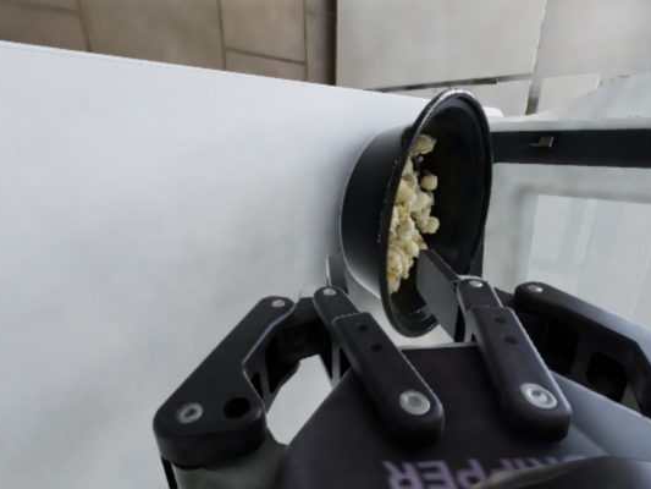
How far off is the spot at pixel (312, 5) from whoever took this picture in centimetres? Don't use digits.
one hundred ten centimetres
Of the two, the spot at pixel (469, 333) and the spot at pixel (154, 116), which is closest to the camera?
the spot at pixel (469, 333)
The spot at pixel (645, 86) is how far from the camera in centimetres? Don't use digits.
twenty-seven centimetres
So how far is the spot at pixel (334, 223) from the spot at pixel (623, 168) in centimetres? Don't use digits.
twenty-five centimetres
